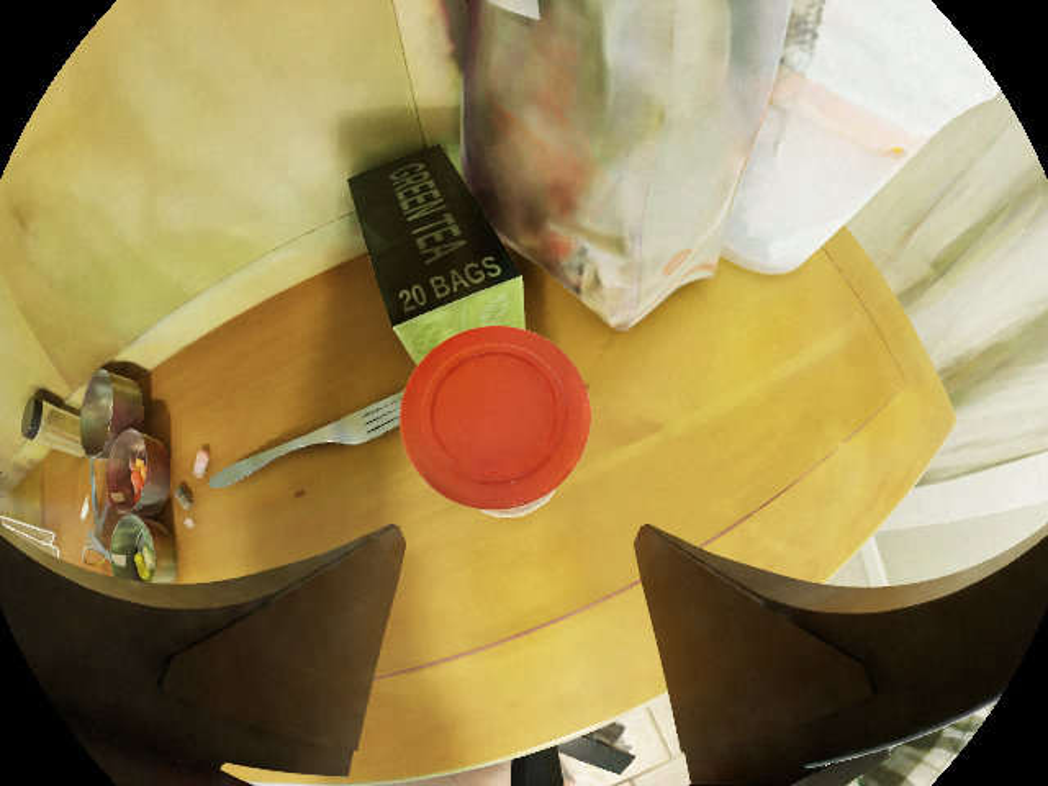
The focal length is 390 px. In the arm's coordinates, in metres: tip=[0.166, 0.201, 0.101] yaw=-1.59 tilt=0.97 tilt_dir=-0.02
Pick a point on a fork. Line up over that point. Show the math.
Fork: at (356, 421)
Going straight down, the gripper lands at: (522, 532)
Offset right in the image ≈ -0.109 m
Offset up in the image ≈ 0.067 m
Image right, in the arm's axes = (cos(yaw), sin(yaw)) = (cos(-1.59), sin(-1.59)) = (-0.019, -1.000)
Image up, in the arm's axes = (-sin(yaw), cos(yaw)) = (1.000, -0.019)
Move = offset right * image right + offset up * image up = -0.109 * (-0.019, -1.000) + 0.067 * (1.000, -0.019) = (0.069, 0.108) m
Target = tip + move = (0.166, 0.201) + (0.069, 0.108) = (0.235, 0.309) m
Length of the move = sqrt(0.069^2 + 0.108^2) = 0.128 m
Lined up to begin with (within 0.02 m)? 0.128 >= 0.02, so no
